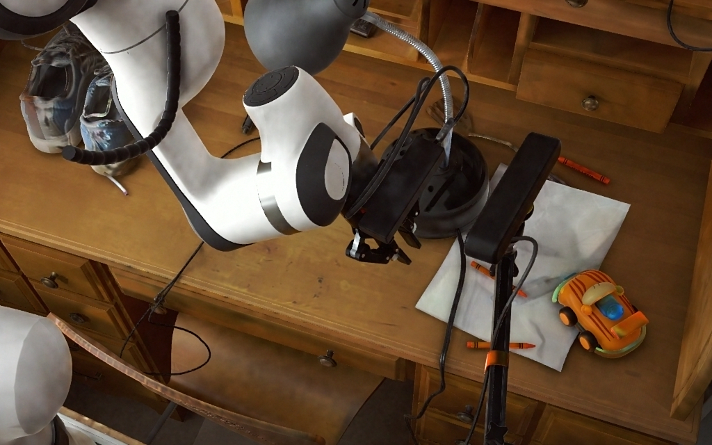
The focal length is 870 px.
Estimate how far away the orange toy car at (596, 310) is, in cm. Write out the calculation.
Real size ≈ 13.0 cm
Opposite edges: (568, 276), (630, 351)
Size in the image = √((630 - 568)² + (351 - 276)²) = 97 px
Distance from the camera = focal length × real size / size in the image = 870 × 13.0 / 97 = 116.6 cm
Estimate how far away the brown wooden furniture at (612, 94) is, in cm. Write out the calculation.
Real size ≈ 20.1 cm
Opposite edges: (520, 73), (673, 108)
Size in the image = √((673 - 520)² + (108 - 73)²) = 157 px
Distance from the camera = focal length × real size / size in the image = 870 × 20.1 / 157 = 111.4 cm
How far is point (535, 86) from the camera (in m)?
1.179
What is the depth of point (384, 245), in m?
1.137
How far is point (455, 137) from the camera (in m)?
1.304
